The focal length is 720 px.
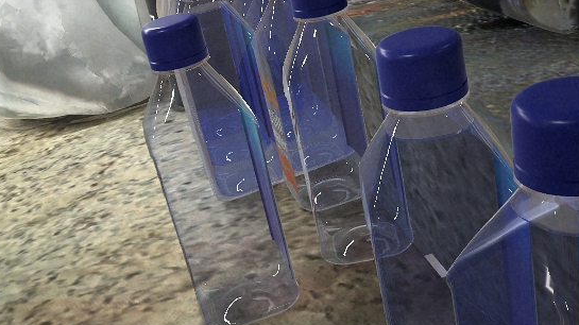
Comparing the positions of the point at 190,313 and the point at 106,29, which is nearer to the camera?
the point at 190,313

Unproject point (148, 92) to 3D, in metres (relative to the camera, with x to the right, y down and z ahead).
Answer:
(-0.166, -0.082, 0.846)

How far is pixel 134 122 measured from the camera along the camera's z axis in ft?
2.58

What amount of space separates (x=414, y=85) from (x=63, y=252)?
0.39 m

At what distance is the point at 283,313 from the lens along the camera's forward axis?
0.43 meters

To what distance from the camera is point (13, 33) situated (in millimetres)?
761

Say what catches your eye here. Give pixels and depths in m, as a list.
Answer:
- water bottle [199, 146]: 0.369 m

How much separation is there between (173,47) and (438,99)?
0.524 ft

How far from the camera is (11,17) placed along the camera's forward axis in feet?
2.51

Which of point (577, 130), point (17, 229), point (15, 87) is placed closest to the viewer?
point (577, 130)

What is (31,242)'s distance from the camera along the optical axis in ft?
1.91

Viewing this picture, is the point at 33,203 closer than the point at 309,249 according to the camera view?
No

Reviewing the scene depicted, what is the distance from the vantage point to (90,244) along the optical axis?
0.56m

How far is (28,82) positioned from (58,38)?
0.191 feet

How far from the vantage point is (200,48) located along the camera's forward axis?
14.57 inches

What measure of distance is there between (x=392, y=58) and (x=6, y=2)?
0.63m

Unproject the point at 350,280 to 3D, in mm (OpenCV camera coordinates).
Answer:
(37, 73, 445)

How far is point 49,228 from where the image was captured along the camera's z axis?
0.60 meters
